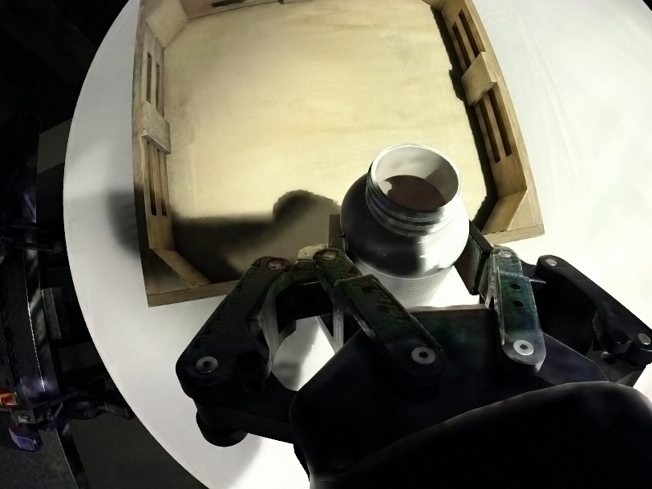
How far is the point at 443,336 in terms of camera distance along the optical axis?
0.287ft

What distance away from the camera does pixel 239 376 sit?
7.7cm

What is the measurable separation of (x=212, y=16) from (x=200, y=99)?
0.099 meters

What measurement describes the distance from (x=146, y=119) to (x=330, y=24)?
19.0 centimetres

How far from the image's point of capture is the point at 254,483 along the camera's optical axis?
270 millimetres

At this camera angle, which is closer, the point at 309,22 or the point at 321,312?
the point at 321,312

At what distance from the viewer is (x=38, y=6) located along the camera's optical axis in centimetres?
64.2

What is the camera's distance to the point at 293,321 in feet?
0.406

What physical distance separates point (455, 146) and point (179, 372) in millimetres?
287

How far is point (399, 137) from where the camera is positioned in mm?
291

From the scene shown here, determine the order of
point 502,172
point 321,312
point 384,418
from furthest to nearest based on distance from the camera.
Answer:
point 502,172 → point 321,312 → point 384,418

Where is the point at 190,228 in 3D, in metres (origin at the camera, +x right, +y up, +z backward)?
(-0.113, 0.014, -0.282)

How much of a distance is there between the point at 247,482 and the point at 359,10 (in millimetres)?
459

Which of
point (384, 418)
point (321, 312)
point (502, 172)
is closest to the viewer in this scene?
point (384, 418)

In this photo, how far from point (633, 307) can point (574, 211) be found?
0.140m

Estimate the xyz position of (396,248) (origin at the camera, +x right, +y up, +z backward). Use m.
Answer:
(0.027, -0.002, -0.132)

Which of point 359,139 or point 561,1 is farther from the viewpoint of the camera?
point 561,1

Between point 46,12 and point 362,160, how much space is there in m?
1.162

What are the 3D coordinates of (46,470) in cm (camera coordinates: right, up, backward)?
(-36.1, -28.3, -29.0)

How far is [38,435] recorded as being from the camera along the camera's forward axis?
0.250m

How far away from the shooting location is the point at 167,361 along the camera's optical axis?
27.7cm

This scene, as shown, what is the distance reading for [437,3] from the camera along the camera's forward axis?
29.3cm

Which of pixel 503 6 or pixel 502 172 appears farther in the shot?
pixel 503 6
